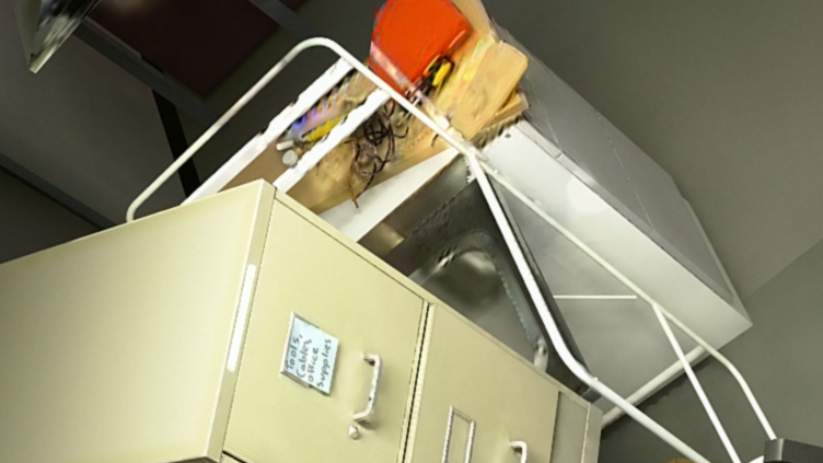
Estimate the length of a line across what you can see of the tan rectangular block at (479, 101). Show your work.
Physical size ≈ 18.4 cm
Edges: (459, 134), (514, 47)
Size in the image = √((514 - 459)² + (134 - 47)²) = 103 px
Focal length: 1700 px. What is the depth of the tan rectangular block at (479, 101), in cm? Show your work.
Depth = focal length · physical size / size in the image = 1700 · 18.4 / 103 = 303.7 cm
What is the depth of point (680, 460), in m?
3.410
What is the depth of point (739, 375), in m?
3.541
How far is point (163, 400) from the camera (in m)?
2.104
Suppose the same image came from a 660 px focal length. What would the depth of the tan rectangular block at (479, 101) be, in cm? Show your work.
Depth = focal length · physical size / size in the image = 660 · 18.4 / 103 = 117.9 cm
